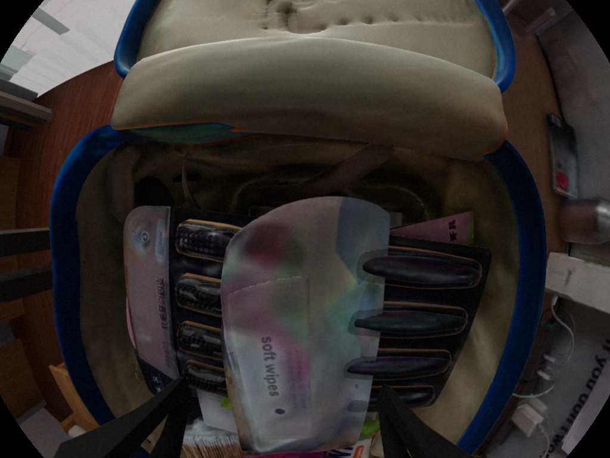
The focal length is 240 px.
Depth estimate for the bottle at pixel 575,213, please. 16.7 centimetres
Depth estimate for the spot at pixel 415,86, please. 7.1 centimetres
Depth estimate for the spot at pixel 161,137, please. 10.4 centimetres
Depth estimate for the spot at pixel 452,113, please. 7.1 centimetres
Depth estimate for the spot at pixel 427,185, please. 17.4 centimetres
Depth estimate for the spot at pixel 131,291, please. 13.0 centimetres
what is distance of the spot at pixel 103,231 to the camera 13.5 centimetres
